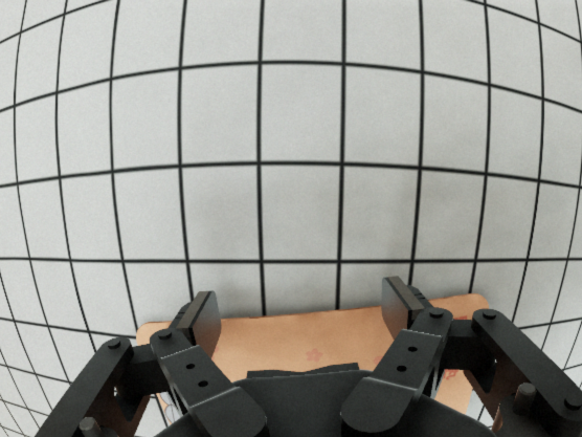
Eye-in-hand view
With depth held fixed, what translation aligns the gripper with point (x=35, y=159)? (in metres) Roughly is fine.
left: 0.15; up: 0.08
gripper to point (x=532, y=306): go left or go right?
right
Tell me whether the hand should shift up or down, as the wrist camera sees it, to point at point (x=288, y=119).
up
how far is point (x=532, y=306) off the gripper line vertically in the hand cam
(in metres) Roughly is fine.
down: 0.02
